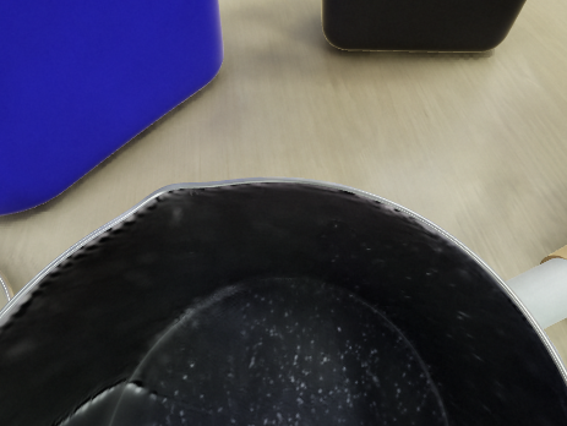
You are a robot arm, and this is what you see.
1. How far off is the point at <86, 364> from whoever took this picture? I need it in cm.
12.6
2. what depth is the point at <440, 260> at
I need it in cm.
11.0
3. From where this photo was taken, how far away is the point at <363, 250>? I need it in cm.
13.8
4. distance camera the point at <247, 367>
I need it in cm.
15.0
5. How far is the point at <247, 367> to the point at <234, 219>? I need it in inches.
2.9
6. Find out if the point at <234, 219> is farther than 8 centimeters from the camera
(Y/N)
Y
